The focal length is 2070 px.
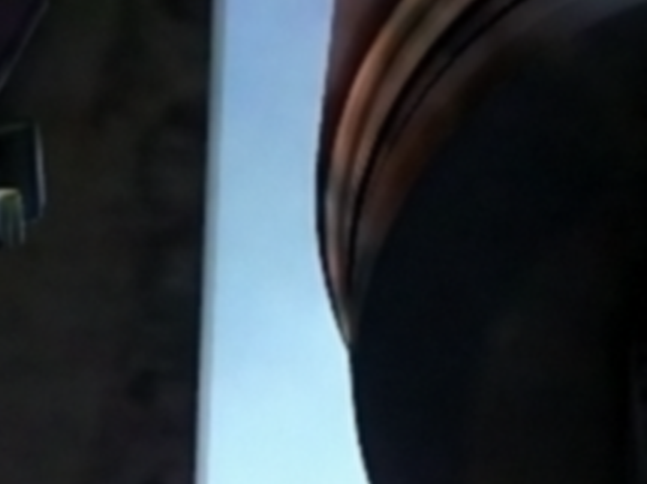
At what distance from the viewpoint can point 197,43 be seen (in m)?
1.178

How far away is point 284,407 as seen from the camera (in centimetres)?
44.9

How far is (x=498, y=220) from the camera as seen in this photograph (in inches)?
6.57

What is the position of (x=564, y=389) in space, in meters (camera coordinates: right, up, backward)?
(0.020, -0.012, -0.169)

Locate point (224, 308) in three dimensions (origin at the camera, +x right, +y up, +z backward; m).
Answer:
(-0.021, -0.014, -0.440)

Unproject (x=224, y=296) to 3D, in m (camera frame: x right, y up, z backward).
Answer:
(-0.021, -0.011, -0.439)

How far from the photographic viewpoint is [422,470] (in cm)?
17.7

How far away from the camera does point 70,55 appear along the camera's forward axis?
1.182 meters

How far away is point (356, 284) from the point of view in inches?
7.22

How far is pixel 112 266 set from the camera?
123.1 cm

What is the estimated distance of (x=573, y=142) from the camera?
0.164 m

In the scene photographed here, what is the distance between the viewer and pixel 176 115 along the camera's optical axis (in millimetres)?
1195
